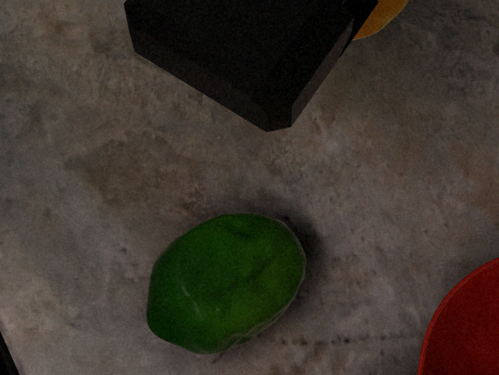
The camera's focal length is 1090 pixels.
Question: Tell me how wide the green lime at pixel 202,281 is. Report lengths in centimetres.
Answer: Around 6.8 centimeters

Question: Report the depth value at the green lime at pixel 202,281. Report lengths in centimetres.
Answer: Around 41.8 centimeters

